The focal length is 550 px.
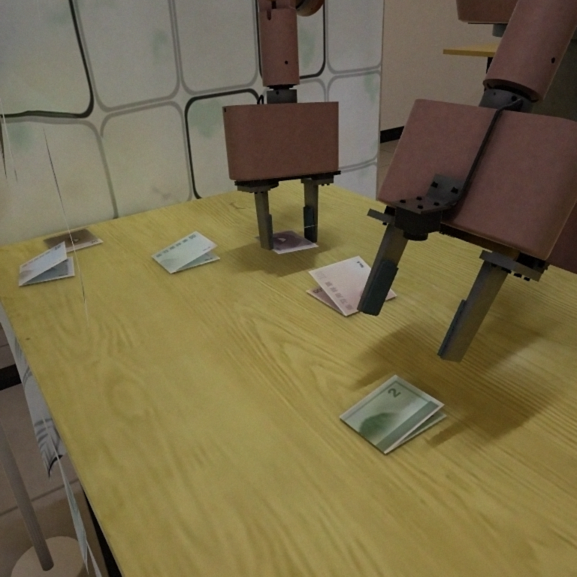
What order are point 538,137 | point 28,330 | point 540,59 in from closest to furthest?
point 538,137
point 540,59
point 28,330

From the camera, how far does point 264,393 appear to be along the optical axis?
491mm

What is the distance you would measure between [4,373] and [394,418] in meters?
1.664

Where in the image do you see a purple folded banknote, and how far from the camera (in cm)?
[288, 243], 70.3 cm

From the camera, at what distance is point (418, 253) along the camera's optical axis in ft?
2.416

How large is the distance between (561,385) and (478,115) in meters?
0.251

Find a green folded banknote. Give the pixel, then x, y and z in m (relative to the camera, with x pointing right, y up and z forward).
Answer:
(386, 425), at (0.078, -0.109, 0.440)

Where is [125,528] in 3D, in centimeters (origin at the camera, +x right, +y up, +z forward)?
(-10.9, -16.1, 37.1)

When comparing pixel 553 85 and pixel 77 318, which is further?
pixel 553 85

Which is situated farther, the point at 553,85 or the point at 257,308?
the point at 553,85

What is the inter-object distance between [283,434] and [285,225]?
1.505ft

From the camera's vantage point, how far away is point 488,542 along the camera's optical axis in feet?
1.149

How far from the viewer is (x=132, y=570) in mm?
343

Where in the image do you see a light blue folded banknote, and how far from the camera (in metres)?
(55,258), 0.721 metres

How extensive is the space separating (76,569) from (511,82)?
4.039ft

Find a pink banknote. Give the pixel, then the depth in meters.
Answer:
[333,292], 0.621 meters

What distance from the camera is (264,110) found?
2.031 feet

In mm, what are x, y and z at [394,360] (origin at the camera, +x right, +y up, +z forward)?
(101, -68, 527)

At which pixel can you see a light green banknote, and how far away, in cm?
[176, 258], 73.9 cm

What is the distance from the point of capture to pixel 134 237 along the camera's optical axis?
83.0cm

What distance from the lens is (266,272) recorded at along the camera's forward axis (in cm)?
70.7

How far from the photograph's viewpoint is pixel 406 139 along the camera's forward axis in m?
0.428
